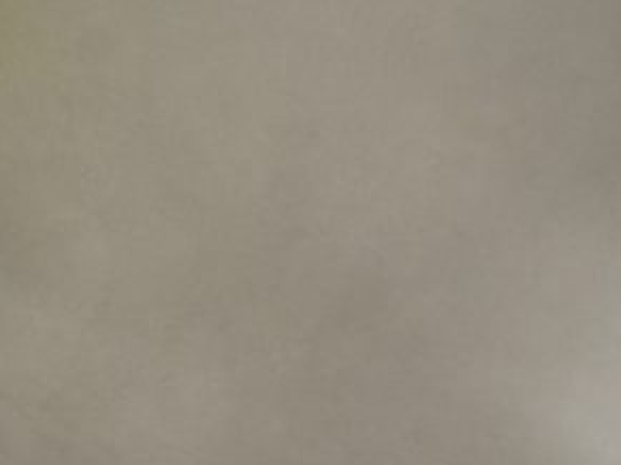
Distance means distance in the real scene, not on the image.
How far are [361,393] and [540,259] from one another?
0.281ft

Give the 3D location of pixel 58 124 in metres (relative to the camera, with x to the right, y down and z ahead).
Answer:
(-0.090, -0.038, 0.118)

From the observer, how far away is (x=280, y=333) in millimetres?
152

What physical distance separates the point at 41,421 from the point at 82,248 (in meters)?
0.08

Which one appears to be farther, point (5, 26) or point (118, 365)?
point (118, 365)

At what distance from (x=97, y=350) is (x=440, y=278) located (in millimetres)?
136

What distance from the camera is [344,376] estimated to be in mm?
161

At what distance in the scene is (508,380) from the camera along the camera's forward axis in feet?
0.57

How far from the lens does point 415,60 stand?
0.13 meters

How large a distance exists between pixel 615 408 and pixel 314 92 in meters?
0.18

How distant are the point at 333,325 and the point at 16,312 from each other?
0.405ft

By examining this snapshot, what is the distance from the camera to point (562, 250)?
0.528ft

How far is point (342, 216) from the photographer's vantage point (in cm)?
14.4

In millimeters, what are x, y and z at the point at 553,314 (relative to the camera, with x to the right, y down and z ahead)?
(90, 30, 168)

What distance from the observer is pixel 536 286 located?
16.3cm

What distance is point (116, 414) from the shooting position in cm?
15.1

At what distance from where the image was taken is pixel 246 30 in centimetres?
12.1

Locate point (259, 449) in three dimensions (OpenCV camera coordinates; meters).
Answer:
(-0.024, 0.088, 0.164)
